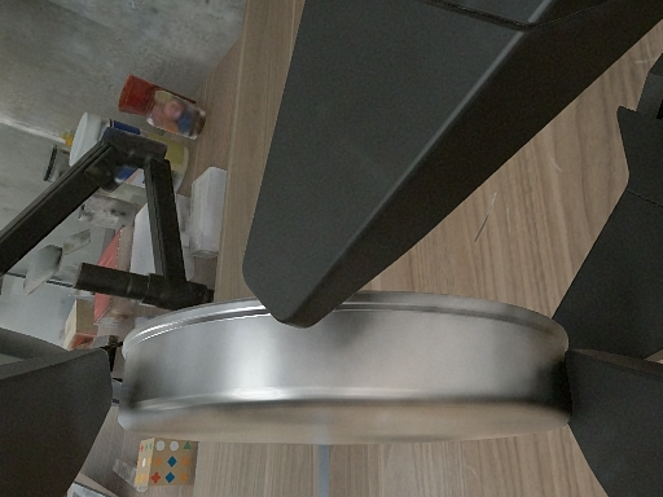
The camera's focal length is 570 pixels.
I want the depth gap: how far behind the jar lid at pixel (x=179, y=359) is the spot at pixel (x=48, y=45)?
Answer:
approximately 40.7in
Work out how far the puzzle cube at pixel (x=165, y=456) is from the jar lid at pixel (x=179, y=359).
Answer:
approximately 29.6in
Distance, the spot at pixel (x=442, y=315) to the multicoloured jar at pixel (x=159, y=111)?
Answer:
approximately 42.1in
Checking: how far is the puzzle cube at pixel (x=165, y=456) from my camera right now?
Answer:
approximately 29.8in
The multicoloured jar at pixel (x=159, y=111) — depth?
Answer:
approximately 41.7in
